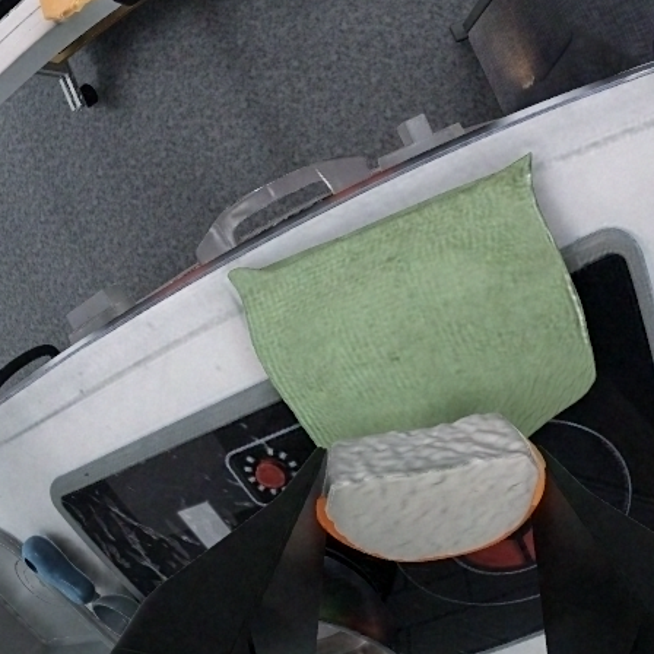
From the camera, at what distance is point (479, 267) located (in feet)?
0.493

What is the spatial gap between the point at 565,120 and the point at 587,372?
8.7 centimetres

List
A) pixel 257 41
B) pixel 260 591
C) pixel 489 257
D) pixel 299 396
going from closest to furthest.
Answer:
pixel 260 591
pixel 489 257
pixel 299 396
pixel 257 41

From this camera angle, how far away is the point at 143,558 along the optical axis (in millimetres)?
221

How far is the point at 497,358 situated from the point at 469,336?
13 mm

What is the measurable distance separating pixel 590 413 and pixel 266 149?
0.705 m

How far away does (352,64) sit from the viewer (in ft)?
2.328

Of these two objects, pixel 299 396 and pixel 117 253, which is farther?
pixel 117 253

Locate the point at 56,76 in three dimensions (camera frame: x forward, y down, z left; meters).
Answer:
(0.669, -0.395, 0.450)

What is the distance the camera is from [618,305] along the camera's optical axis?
0.156 metres

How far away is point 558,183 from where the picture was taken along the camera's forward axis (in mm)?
149

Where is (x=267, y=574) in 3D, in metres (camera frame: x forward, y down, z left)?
(0.082, 0.044, 0.012)

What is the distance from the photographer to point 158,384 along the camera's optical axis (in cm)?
19.0

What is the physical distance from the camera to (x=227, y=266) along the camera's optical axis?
171 mm

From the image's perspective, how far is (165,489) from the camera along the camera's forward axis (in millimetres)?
203

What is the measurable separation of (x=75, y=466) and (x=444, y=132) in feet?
0.719

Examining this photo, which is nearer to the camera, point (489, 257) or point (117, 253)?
point (489, 257)
